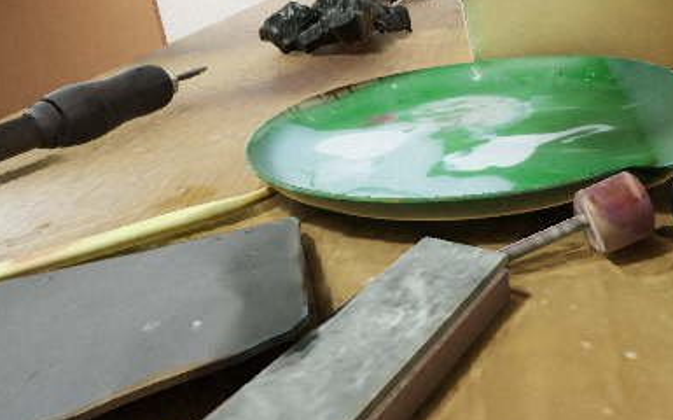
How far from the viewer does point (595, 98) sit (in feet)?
0.68

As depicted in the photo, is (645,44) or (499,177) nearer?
(499,177)

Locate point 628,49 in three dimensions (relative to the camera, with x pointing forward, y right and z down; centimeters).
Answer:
(23.2, 10.3, -5.6)

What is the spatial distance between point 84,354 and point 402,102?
0.515ft

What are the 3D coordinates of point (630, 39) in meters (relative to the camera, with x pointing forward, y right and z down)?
(0.230, 0.103, -0.060)

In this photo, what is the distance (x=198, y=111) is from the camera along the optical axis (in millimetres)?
300

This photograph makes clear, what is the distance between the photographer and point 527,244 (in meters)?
0.12

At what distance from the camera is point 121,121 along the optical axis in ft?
0.92

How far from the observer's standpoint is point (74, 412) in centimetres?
9.9

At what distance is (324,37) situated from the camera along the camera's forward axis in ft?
1.23

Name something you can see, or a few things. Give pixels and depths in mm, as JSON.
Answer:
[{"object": "green round tray", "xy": [556, 130], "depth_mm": 187}, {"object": "dark grey square sheet", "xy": [56, 343], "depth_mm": 119}]

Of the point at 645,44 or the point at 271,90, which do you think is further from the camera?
the point at 271,90

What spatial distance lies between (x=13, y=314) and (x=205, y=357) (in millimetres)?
59

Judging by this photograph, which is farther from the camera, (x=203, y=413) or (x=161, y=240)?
(x=161, y=240)

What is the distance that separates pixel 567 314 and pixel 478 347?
17 millimetres

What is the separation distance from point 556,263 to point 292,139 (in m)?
0.11

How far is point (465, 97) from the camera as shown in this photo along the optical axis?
0.771 ft

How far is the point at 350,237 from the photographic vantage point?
152 millimetres
